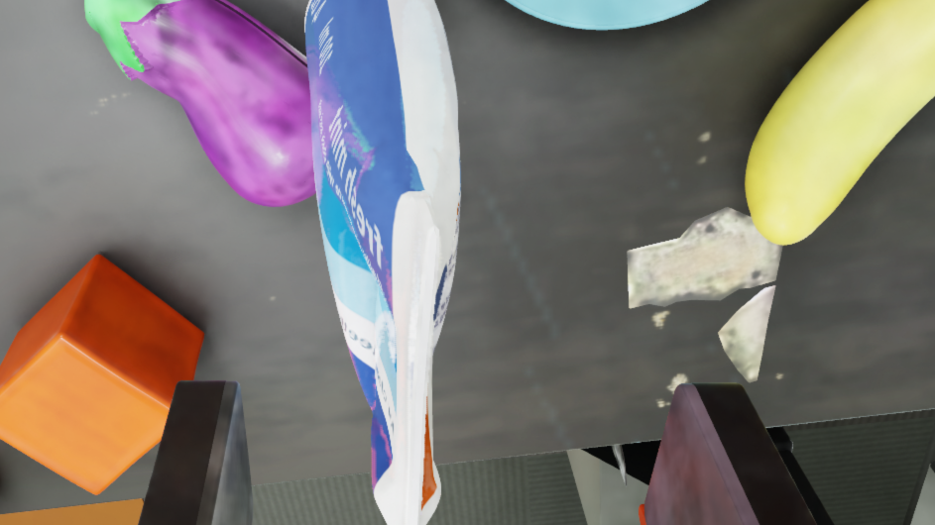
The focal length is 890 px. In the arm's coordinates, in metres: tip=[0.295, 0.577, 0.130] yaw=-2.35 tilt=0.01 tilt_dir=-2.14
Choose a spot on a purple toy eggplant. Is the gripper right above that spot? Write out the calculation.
Purple toy eggplant: at (237, 70)
Spot straight below the gripper: (431, 286)
Gap right in the image ≈ -0.040 m
Gap up in the image ≈ -0.004 m
Image right, in the arm's axes = (cos(yaw), sin(yaw)) = (cos(-2.35), sin(-2.35)) = (-0.703, -0.711)
Image up, in the arm's axes = (-sin(yaw), cos(yaw)) = (0.711, -0.703)
Move = gap right * image right + gap up * image up = -0.040 * (-0.703, -0.711) + (-0.004) * (0.711, -0.703) = (0.025, 0.031) m
Target = tip + move = (0.295, 0.577) + (0.025, 0.031) = (0.320, 0.608) m
Distance to move = sqrt(0.025^2 + 0.031^2) = 0.040 m
Lined up (within 0.02 m)? 0.040 >= 0.02, so no
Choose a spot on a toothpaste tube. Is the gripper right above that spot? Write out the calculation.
Toothpaste tube: at (373, 105)
Spot straight below the gripper: (431, 286)
Gap right in the image ≈ -0.008 m
Gap up in the image ≈ 0.026 m
Image right, in the arm's axes = (cos(yaw), sin(yaw)) = (cos(-2.35), sin(-2.35)) = (-0.703, -0.711)
Image up, in the arm's axes = (-sin(yaw), cos(yaw)) = (0.711, -0.703)
Move = gap right * image right + gap up * image up = -0.008 * (-0.703, -0.711) + 0.026 * (0.711, -0.703) = (0.024, -0.013) m
Target = tip + move = (0.295, 0.577) + (0.024, -0.013) = (0.319, 0.564) m
Distance to move = sqrt(0.024^2 + (-0.013)^2) = 0.027 m
Lined up (within 0.02 m)? 0.027 >= 0.02, so no
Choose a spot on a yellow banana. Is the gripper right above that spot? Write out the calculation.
Yellow banana: at (874, 89)
Spot straight below the gripper: (431, 286)
Gap right in the image ≈ 0.122 m
Gap up in the image ≈ -0.011 m, ignoring height (the point only appears above the landing spot because of the viewpoint)
Image right, in the arm's axes = (cos(yaw), sin(yaw)) = (cos(-2.35), sin(-2.35)) = (-0.703, -0.711)
Image up, in the arm's axes = (-sin(yaw), cos(yaw)) = (0.711, -0.703)
Move = gap right * image right + gap up * image up = 0.122 * (-0.703, -0.711) + (-0.011) * (0.711, -0.703) = (-0.094, -0.079) m
Target = tip + move = (0.295, 0.577) + (-0.094, -0.079) = (0.201, 0.498) m
Distance to move = sqrt((-0.094)^2 + (-0.079)^2) = 0.123 m
Lined up (within 0.02 m)? 0.123 >= 0.02, so no
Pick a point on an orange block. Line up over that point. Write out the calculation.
Orange block: at (102, 395)
Spot straight below the gripper: (431, 286)
Gap right in the image ≈ -0.086 m
Gap up in the image ≈ -0.096 m
Image right, in the arm's axes = (cos(yaw), sin(yaw)) = (cos(-2.35), sin(-2.35)) = (-0.703, -0.711)
Image up, in the arm's axes = (-sin(yaw), cos(yaw)) = (0.711, -0.703)
Move = gap right * image right + gap up * image up = -0.086 * (-0.703, -0.711) + (-0.096) * (0.711, -0.703) = (-0.008, 0.129) m
Target = tip + move = (0.295, 0.577) + (-0.008, 0.129) = (0.287, 0.706) m
Distance to move = sqrt((-0.008)^2 + 0.129^2) = 0.129 m
Lined up before moving (within 0.02 m)? 0.129 >= 0.02, so no
